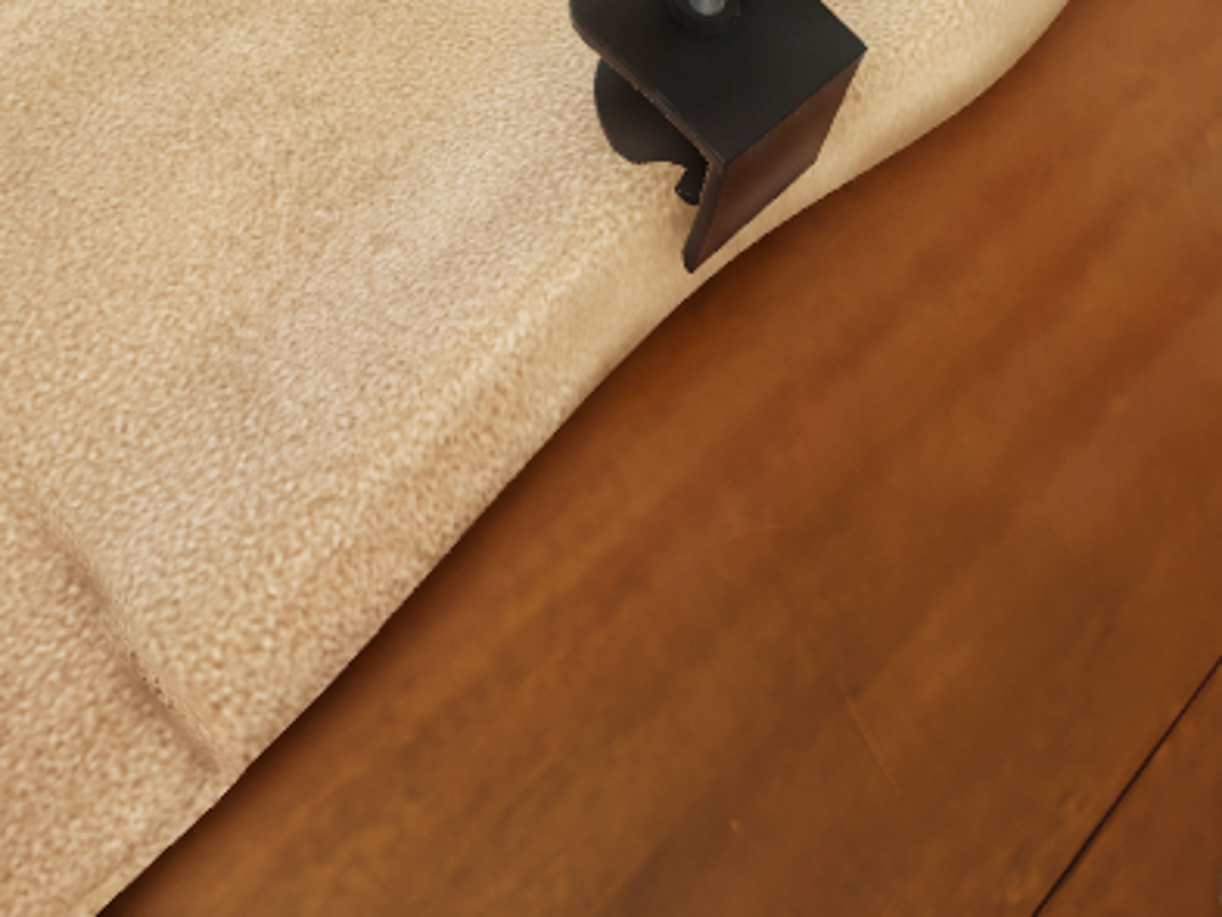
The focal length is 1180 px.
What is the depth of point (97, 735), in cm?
23.8
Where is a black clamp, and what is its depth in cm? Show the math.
Pixel: (704, 38)
Edge pixels: (587, 43), (842, 20)
Size in pixels = √((842 - 587)² + (43 - 20)²) = 256 px
Physical size ≈ 5.8 cm
Depth = focal length × physical size / size in pixels = 1180 × 5.8 / 256 = 26.7 cm
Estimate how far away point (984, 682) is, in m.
0.29
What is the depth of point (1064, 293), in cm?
33.5
